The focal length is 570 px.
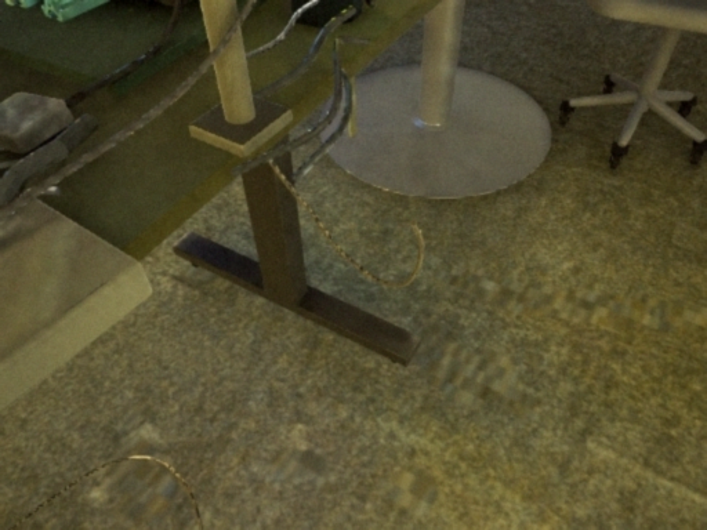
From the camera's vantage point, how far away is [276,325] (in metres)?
1.27

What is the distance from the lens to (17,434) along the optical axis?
1106mm

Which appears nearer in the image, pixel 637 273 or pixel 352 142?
pixel 637 273

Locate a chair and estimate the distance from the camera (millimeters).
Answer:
(682, 14), 1288 millimeters

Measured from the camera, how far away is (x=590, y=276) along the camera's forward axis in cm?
135.6

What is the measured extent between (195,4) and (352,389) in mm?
794

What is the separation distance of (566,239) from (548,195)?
6.71 inches

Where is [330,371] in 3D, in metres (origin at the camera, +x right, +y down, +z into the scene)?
(-0.047, 0.223, 1.190)

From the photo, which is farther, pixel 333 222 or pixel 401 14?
pixel 333 222

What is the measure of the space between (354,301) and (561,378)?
1.551 ft

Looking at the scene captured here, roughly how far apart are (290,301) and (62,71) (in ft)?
2.43

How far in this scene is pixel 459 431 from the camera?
1.10 meters

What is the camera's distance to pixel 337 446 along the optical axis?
1.08m

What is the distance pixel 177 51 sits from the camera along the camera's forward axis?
0.53 metres

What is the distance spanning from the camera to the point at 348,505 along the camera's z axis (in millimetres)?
1005

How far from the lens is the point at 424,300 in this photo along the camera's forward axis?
131.5 cm

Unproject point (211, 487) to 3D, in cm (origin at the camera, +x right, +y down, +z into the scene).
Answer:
(-25.5, 40.2, 103.0)

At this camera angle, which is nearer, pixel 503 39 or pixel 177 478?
pixel 177 478
